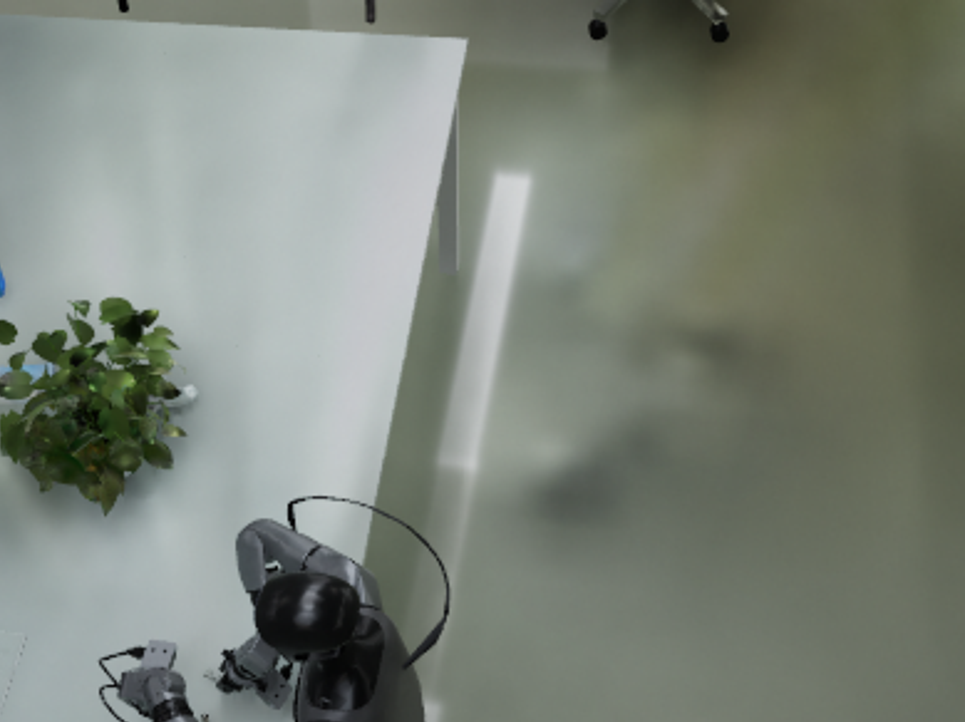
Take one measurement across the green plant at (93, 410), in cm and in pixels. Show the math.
True size ≈ 37.3 cm
Endpoints: (31, 473), (172, 332)
Apparent size = √((172 - 31)² + (473 - 332)²) = 199 px
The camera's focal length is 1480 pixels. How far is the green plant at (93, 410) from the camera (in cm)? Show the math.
Depth = focal length × true size / apparent size = 1480 × 37.3 / 199 = 277.4 cm
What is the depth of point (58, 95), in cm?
350.6
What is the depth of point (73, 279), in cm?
313.1
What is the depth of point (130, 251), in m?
3.166
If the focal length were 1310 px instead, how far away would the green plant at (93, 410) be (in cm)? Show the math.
Depth = focal length × true size / apparent size = 1310 × 37.3 / 199 = 245.5 cm
